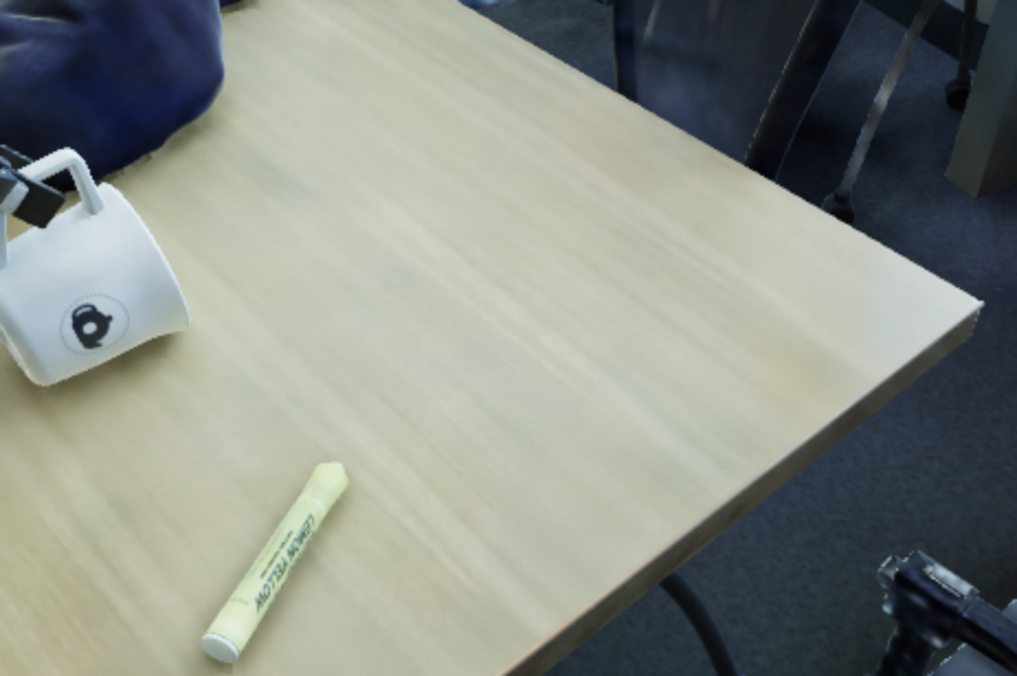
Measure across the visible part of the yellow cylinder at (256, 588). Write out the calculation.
Actual span ≈ 9.0 cm
Edge pixels: (213, 658), (310, 503)
Span in the image = √((310 − 213)² + (658 − 503)²) = 183 px
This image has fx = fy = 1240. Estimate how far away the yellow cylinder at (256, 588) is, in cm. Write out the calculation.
Distance = focal length × actual span ÷ span in the image = 1240 × 9.0 ÷ 183 = 61.0 cm
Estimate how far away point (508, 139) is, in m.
0.911
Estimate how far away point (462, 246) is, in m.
0.817
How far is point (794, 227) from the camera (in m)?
0.844
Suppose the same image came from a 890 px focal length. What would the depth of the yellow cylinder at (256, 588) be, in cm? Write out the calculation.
Distance = focal length × actual span ÷ span in the image = 890 × 9.0 ÷ 183 = 43.8 cm
